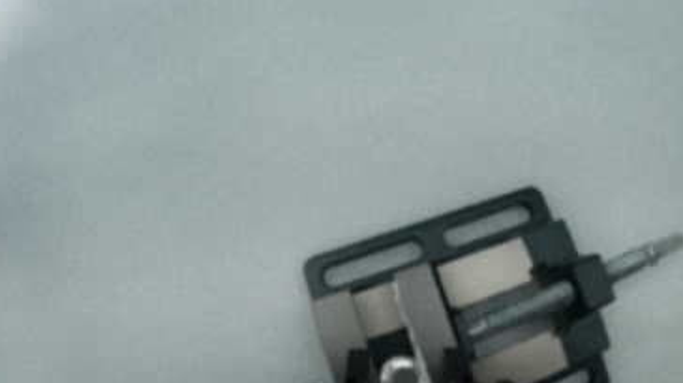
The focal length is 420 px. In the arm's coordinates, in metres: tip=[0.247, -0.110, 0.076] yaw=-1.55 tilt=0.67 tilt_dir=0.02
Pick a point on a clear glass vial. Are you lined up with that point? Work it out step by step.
Clear glass vial: at (404, 370)
Spot straight below the gripper: (403, 357)
Gap right in the image ≈ 0.002 m
Gap up in the image ≈ -0.007 m
Image right, in the arm's axes = (cos(yaw), sin(yaw)) = (cos(-1.55), sin(-1.55)) = (0.021, -1.000)
Image up, in the arm's axes = (-sin(yaw), cos(yaw)) = (1.000, 0.021)
Move = gap right * image right + gap up * image up = 0.002 * (0.021, -1.000) + (-0.007) * (1.000, 0.021) = (-0.007, -0.002) m
Target = tip + move = (0.247, -0.110) + (-0.007, -0.002) = (0.240, -0.112) m
Distance to move = sqrt((-0.007)^2 + (-0.002)^2) = 0.007 m
Lined up (within 0.02 m)? 0.007 < 0.02, so yes
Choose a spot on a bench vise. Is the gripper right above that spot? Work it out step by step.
Bench vise: at (526, 245)
Spot straight below the gripper: (403, 357)
Gap right in the image ≈ 0.071 m
Gap up in the image ≈ 0.059 m
Image right, in the arm's axes = (cos(yaw), sin(yaw)) = (cos(-1.55), sin(-1.55)) = (0.021, -1.000)
Image up, in the arm's axes = (-sin(yaw), cos(yaw)) = (1.000, 0.021)
Move = gap right * image right + gap up * image up = 0.071 * (0.021, -1.000) + 0.059 * (1.000, 0.021) = (0.060, -0.070) m
Target = tip + move = (0.247, -0.110) + (0.060, -0.070) = (0.307, -0.180) m
Distance to move = sqrt(0.060^2 + (-0.070)^2) = 0.092 m
Lined up (within 0.02 m)? 0.092 >= 0.02, so no
